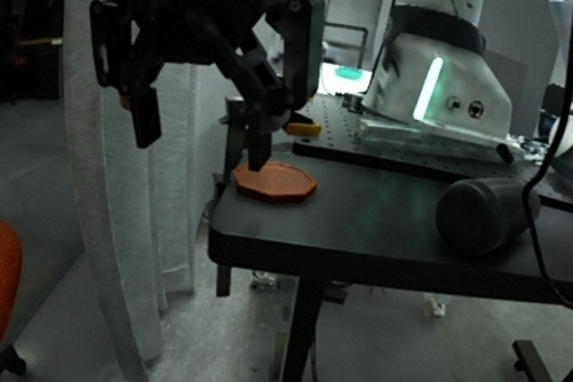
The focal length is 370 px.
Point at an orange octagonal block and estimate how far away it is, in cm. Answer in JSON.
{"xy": [268, 188], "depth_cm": 26.1}
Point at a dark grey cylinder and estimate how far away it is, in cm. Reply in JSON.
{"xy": [482, 219], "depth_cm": 21.1}
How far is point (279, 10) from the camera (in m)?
0.14
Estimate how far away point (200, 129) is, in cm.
142.1
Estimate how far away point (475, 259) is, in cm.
23.8
